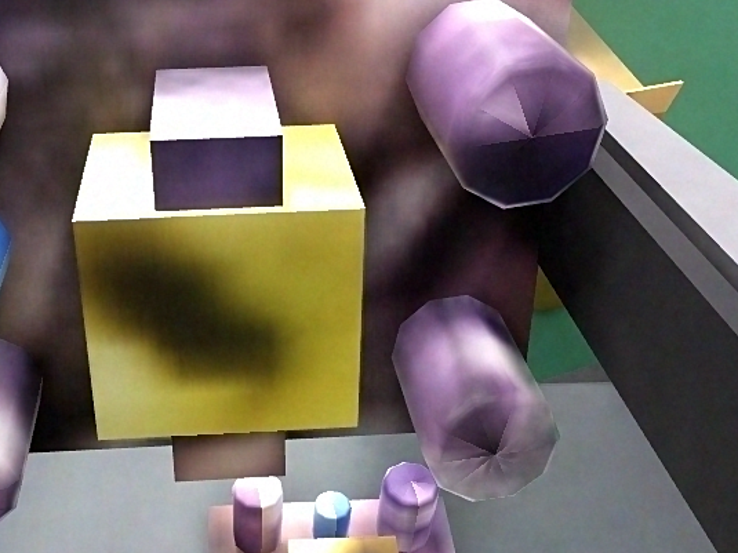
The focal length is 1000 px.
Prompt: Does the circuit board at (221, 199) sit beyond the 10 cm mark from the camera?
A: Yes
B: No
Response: B: No

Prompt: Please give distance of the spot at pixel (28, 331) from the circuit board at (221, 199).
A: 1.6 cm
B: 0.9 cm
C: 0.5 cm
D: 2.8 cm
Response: D: 2.8 cm

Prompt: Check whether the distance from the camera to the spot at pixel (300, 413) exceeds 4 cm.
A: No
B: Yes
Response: B: Yes

